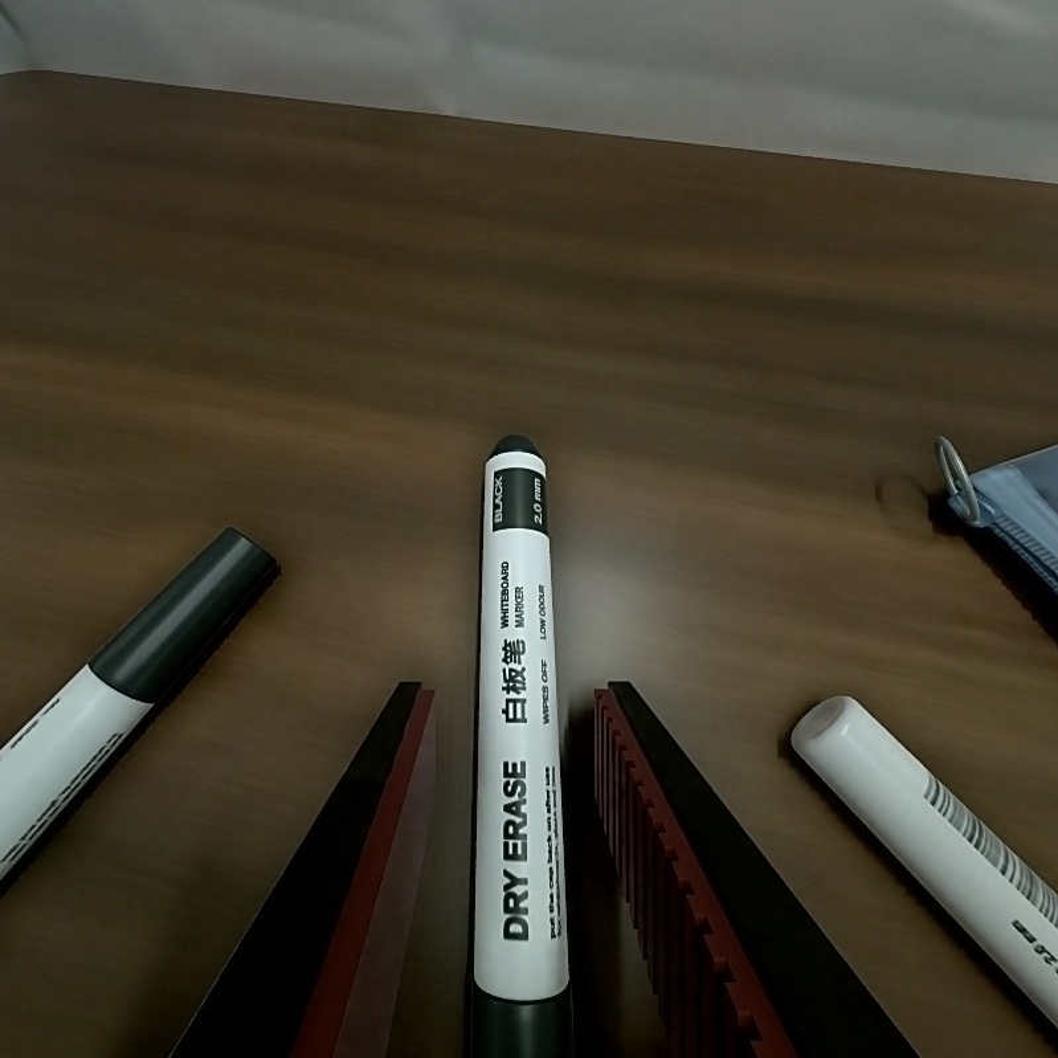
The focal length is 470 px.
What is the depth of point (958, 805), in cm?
8.7
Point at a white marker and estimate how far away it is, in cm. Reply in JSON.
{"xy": [518, 779], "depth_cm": 8.7}
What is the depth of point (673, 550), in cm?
12.8
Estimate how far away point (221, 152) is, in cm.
23.3
